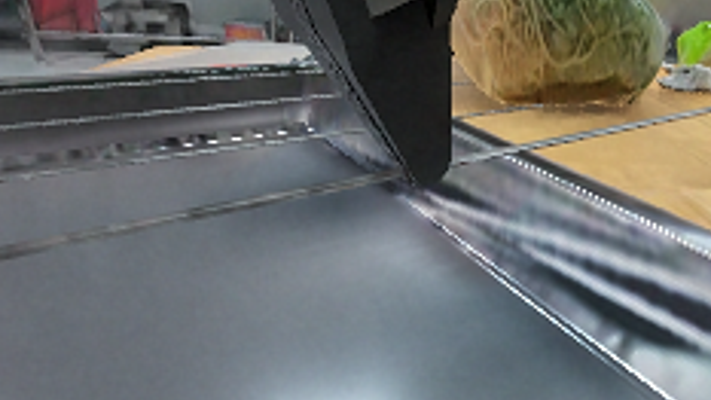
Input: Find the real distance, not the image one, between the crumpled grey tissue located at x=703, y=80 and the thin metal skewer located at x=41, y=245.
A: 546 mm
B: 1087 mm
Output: A: 546 mm
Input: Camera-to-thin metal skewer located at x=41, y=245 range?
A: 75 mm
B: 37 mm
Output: A: 75 mm
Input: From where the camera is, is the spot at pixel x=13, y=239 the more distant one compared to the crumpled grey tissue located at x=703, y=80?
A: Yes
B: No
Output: B: No
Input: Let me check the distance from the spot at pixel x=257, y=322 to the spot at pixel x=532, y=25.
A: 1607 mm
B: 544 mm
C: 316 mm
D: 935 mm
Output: C: 316 mm
